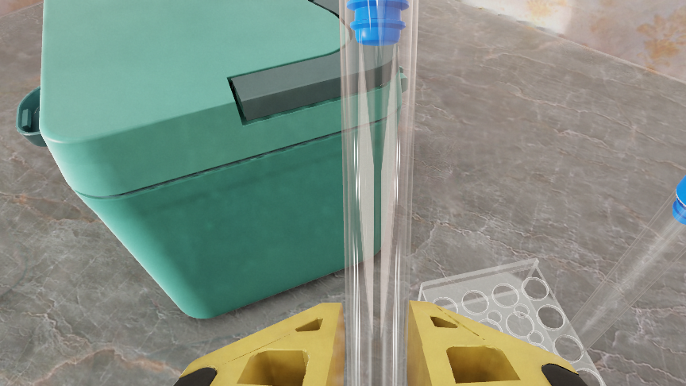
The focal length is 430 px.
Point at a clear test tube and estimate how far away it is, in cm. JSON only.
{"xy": [384, 48], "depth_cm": 7.4}
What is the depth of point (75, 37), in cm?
19.5
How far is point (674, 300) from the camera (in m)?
0.28
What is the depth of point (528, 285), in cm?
29.1
